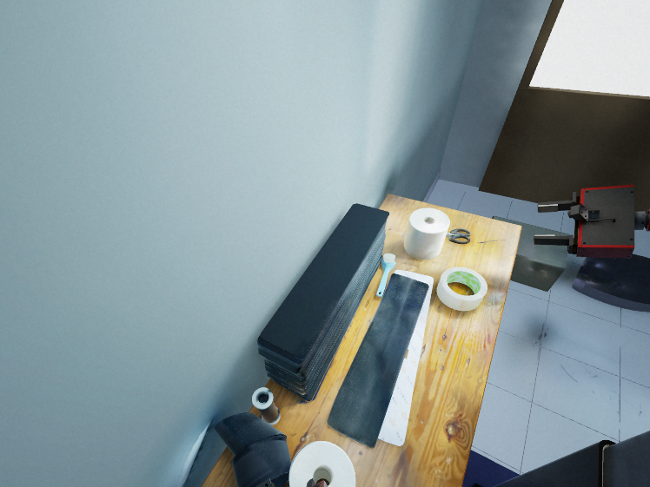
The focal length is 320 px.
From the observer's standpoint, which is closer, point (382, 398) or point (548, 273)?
point (382, 398)

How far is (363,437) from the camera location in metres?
0.62

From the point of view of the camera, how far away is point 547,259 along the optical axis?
1779mm

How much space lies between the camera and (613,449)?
24.66 inches

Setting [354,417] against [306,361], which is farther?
[354,417]

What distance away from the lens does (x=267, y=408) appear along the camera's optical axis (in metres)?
0.58

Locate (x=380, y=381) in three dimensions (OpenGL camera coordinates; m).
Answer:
(0.116, -0.308, -0.700)

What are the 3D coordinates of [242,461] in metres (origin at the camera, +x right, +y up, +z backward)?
(-0.140, -0.373, -0.508)

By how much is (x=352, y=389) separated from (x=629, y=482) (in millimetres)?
464

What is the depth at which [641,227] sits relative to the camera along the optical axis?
72.0cm

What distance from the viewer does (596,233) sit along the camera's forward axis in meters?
0.73

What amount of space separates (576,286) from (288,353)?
73.32 inches

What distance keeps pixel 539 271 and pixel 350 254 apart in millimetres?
1484

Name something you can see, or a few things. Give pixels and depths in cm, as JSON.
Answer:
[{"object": "white roll", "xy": [423, 220], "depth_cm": 91.5}, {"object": "black material strip", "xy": [354, 411], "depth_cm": 65.5}]

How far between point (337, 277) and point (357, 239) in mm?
127

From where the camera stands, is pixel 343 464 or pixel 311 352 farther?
pixel 311 352

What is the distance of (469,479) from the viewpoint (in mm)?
1215

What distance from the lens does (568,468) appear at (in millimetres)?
712
